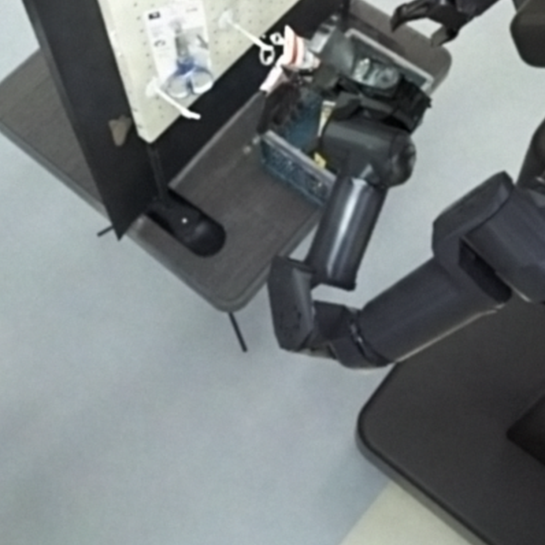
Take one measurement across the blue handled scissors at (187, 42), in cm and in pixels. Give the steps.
True span ≈ 7.9 cm
Endpoints: (152, 50), (207, 39)
Span in pixels = √((207 − 152)² + (50 − 39)²) = 56 px
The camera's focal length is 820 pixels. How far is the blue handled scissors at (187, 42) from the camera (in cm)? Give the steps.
Distance = focal length × true span / span in pixels = 820 × 7.9 / 56 = 115.7 cm
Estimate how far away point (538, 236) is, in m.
0.88
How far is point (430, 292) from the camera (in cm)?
94.8
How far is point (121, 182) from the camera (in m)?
1.50
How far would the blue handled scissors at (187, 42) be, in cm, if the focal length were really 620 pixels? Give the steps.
Distance = focal length × true span / span in pixels = 620 × 7.9 / 56 = 87.5 cm
